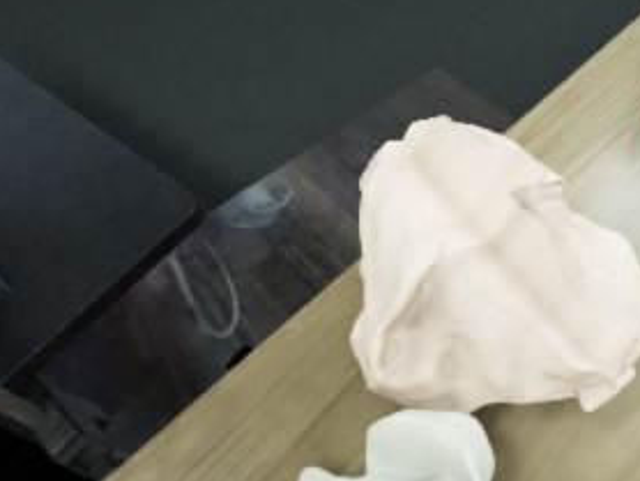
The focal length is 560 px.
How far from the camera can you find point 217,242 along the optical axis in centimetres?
135.9

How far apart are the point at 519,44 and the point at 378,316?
146.7 cm

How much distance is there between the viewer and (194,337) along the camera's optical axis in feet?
4.075

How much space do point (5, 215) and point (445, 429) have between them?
384 mm

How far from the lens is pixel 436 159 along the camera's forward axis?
370mm

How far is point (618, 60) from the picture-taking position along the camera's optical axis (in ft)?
1.701

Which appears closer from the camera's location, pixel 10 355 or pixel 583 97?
pixel 10 355

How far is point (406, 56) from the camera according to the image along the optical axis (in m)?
1.596

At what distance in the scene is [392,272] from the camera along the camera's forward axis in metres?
0.324

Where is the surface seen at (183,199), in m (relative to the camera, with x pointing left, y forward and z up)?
(0.104, 0.464, 0.038)

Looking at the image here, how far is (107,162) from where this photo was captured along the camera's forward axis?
503 mm

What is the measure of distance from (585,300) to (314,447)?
0.655ft

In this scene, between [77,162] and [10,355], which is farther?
[77,162]

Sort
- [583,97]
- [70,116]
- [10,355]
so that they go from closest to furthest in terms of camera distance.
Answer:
[10,355] < [583,97] < [70,116]

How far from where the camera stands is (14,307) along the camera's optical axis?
439mm

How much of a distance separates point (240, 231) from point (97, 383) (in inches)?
16.09

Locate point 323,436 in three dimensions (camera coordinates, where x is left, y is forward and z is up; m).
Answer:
(-0.007, 0.394, -0.123)
